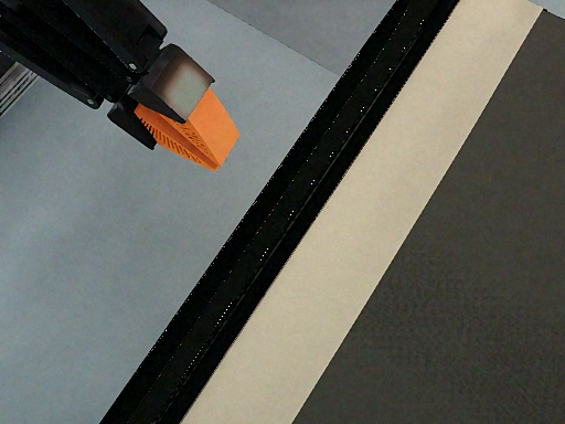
**Given pixel (125, 75) and pixel (51, 334), return the one closer to the camera. Format: JSON**
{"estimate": "pixel (125, 75)"}

**What's the depth of pixel (10, 276) in this frame? I need it in centimeters. Roughly is fine. Format: JSON**
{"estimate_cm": 149}

**Give me the range from the camera to pixel (136, 390). I need it in centimeters. Roughly is fine. Format: JSON**
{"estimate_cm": 58}

**What's the camera's distance to pixel (268, 309)? I need it in centimeters. Roughly is fine. Format: JSON**
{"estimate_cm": 58}

**What's nearer the camera in this picture, pixel (9, 8) or pixel (23, 337)? Format: JSON**
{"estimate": "pixel (9, 8)"}

